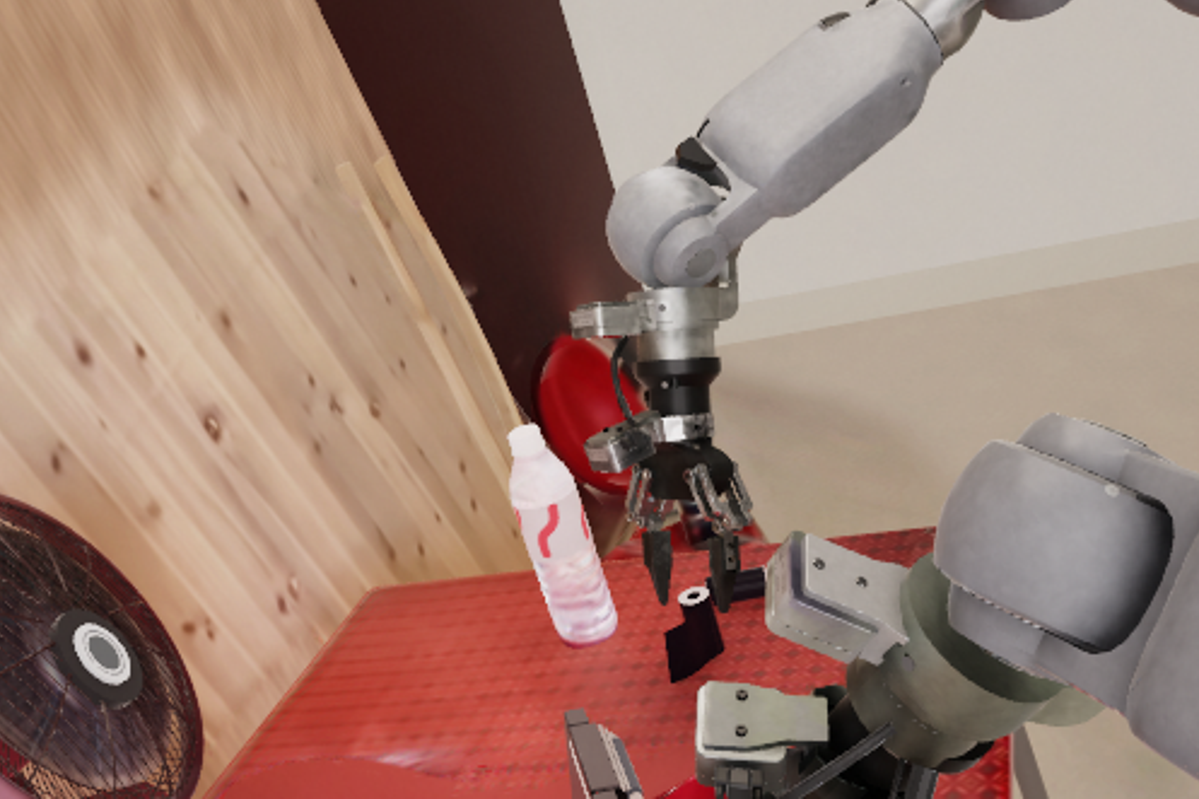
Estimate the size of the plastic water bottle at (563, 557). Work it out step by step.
Actual size ≈ 19.6 cm
Endpoints: (530, 456), (593, 644)
Apparent size = sqrt((593 - 530)^2 + (644 - 456)^2) = 198 px
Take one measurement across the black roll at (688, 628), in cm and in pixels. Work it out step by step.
Actual size ≈ 6.5 cm
Endpoints: (679, 596), (699, 668)
Apparent size = sqrt((699 - 679)^2 + (668 - 596)^2) = 75 px
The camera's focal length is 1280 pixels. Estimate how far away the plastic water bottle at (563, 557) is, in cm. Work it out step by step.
Distance from the camera = focal length * actual size / apparent size = 1280 * 19.6 / 198 = 126.7 cm
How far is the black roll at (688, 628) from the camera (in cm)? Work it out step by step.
Distance from the camera = focal length * actual size / apparent size = 1280 * 6.5 / 75 = 110.9 cm
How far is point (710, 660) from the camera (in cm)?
115.4
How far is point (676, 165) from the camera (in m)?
1.030
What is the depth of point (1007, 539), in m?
0.469
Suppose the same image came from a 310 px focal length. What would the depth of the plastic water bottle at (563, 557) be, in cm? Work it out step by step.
Distance from the camera = focal length * actual size / apparent size = 310 * 19.6 / 198 = 30.7 cm
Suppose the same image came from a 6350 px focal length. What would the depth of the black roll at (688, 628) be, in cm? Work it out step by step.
Distance from the camera = focal length * actual size / apparent size = 6350 * 6.5 / 75 = 550.3 cm
